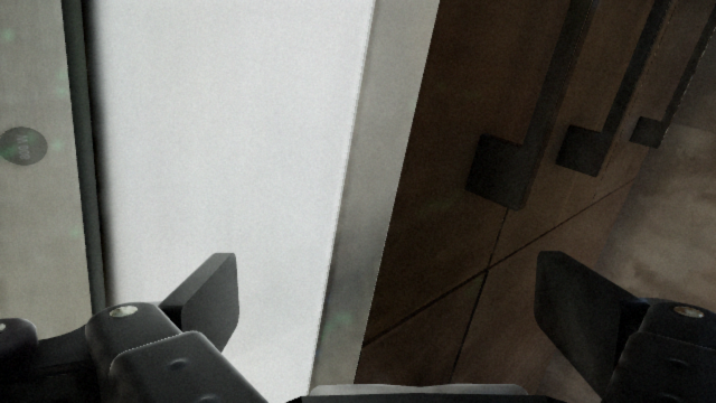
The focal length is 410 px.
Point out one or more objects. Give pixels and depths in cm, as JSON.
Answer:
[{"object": "drawer", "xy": [698, 26], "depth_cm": 59.8}]

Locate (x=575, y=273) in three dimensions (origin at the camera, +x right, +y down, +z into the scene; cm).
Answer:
(5.1, 1.7, 9.7)

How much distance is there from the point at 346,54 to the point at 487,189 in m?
0.133

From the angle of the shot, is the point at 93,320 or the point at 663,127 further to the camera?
the point at 663,127

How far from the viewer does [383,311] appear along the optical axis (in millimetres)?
235

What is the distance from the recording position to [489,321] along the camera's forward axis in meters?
0.407

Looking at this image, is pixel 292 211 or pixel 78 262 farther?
pixel 78 262

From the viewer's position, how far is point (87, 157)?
1.082ft

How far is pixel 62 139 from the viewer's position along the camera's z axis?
30.8cm

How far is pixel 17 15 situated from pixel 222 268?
0.278m

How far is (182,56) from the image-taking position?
0.219 meters

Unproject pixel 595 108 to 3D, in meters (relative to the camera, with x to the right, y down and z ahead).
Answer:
(0.219, -0.086, 0.380)

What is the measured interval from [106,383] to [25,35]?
0.312 m

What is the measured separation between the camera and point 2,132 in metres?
0.281

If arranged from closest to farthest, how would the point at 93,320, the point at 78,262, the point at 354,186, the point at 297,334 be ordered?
the point at 93,320 < the point at 354,186 < the point at 297,334 < the point at 78,262

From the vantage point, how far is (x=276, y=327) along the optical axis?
0.199 meters

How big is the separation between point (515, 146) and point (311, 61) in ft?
0.412

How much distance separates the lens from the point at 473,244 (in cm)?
29.5
